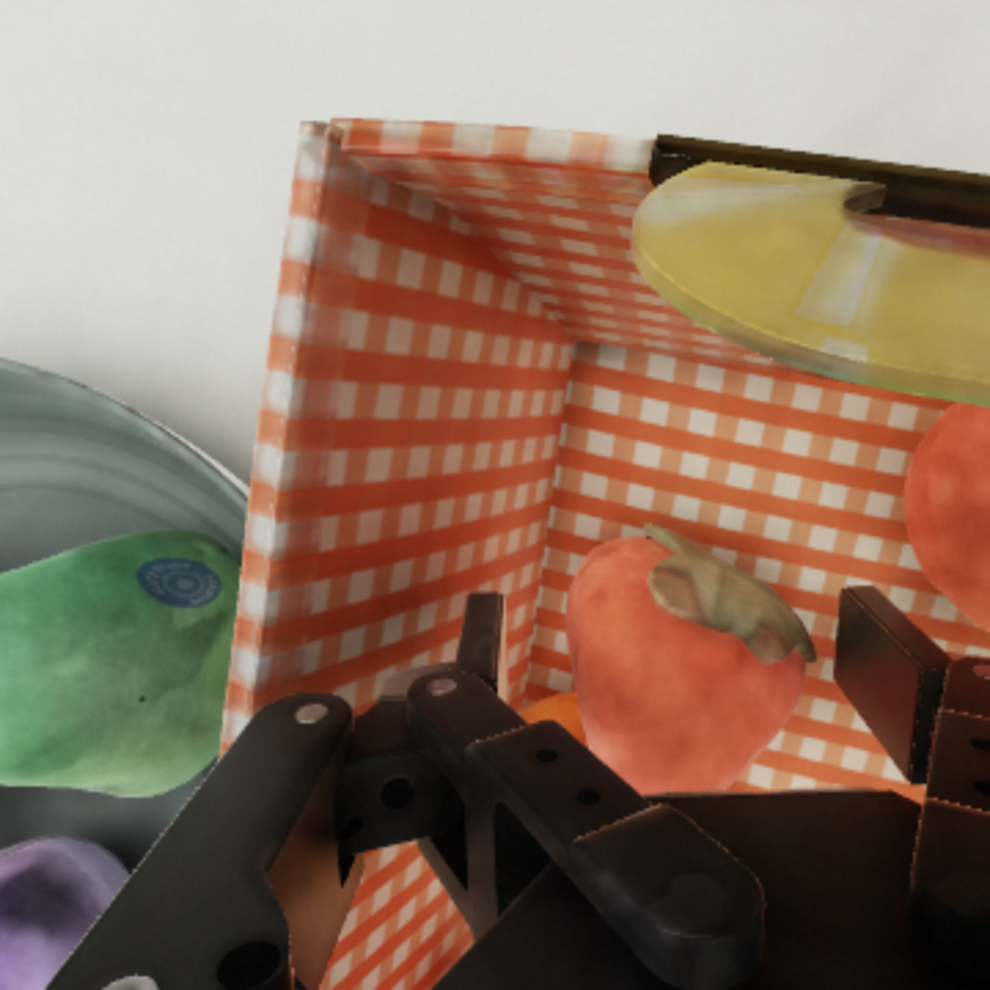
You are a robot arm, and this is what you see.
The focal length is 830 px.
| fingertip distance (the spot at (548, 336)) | 6.6 cm |
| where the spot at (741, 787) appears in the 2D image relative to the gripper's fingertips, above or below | below |
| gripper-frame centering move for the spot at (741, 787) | right by 2.3 cm and down by 5.4 cm |
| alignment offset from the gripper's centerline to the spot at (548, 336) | left by 2.4 cm and up by 5.8 cm |
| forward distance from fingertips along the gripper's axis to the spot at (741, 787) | 1.9 cm |
